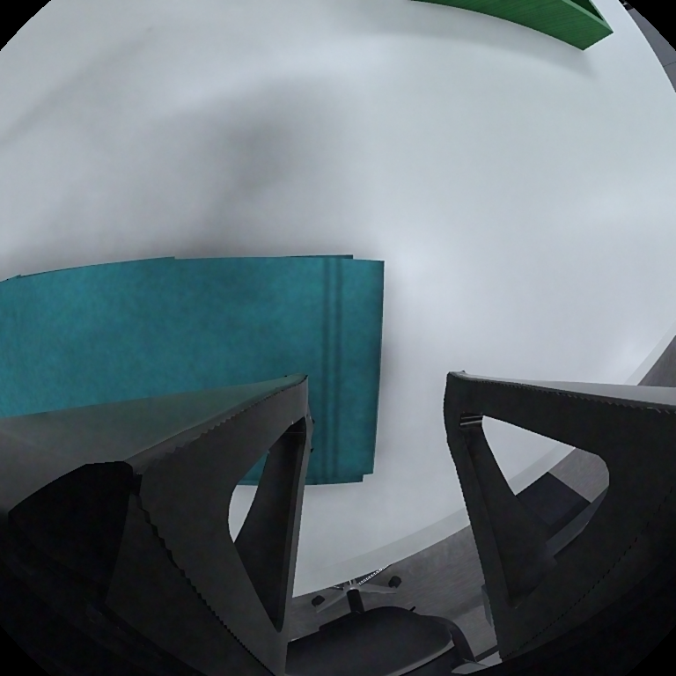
<question>What horizontal-and-vertical displacement aligns the gripper with the surface at (x=635, y=227) in inches? Number only. Use signs: + is right and up.</question>
<answer>(8.2, 3.0)</answer>
<question>up or down, tool frame, gripper line to the surface at (x=334, y=37), how far
Use inches. Number only. Count up as positive.</question>
<answer>5.6</answer>
<question>Report the distance the surface at (x=155, y=78) lies ahead of the fingertips along the gripper's heading. Use inches. Number only.</question>
<answer>1.5</answer>
<question>Relative to the gripper, how far over to the left or right is the surface at (x=334, y=37) in inches? Number only. Use signs: + is right.</question>
<answer>-0.5</answer>
<question>In gripper terms, how much left/right and up/down until the tool tip points at the surface at (x=155, y=78) in inches? Number only. Positive means right and up.</question>
<answer>(-3.6, 4.9)</answer>
<question>how far ahead of the gripper tips is the surface at (x=334, y=37) along its axis
Use inches. Number only.</question>
<answer>2.1</answer>
<question>What distance separates the surface at (x=635, y=227) from the camera in inches? Number only.</question>
<answer>5.4</answer>
